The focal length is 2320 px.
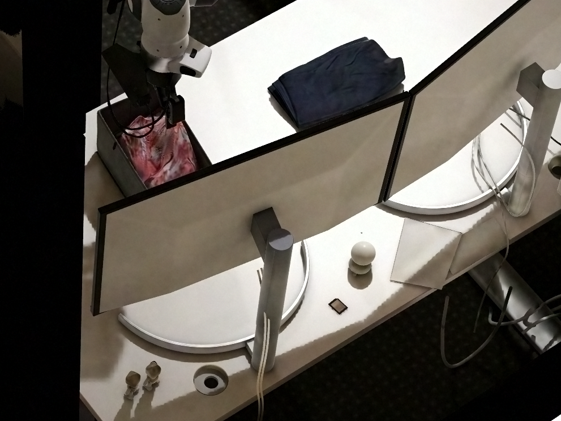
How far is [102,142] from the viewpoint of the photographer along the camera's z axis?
465.1 cm

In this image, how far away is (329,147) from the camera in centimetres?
414.2

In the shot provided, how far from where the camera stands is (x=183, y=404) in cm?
440.3

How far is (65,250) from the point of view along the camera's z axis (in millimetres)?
3389

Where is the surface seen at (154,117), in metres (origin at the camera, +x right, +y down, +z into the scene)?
(-0.253, -0.188, 4.659)

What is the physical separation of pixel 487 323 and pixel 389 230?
2.977 ft

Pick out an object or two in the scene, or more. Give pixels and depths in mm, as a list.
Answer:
- flat white square sheet [429, 254]: 4631 mm
- folded dark blue cloth [353, 86]: 4816 mm
- desk toy [153, 370]: 4362 mm
- monitor [352, 165]: 4217 mm

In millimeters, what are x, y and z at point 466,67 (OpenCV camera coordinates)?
(342, -262, 4254)

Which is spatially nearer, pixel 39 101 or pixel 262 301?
pixel 39 101

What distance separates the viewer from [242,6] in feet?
19.564

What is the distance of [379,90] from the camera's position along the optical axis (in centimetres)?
482.3

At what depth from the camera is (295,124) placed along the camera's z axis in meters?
4.781

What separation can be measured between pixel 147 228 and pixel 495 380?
1591 millimetres

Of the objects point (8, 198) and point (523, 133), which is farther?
point (523, 133)

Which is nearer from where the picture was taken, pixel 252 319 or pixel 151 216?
pixel 151 216

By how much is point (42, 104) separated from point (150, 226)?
1.004m

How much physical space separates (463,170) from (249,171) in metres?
0.800

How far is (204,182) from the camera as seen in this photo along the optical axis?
404.4 cm
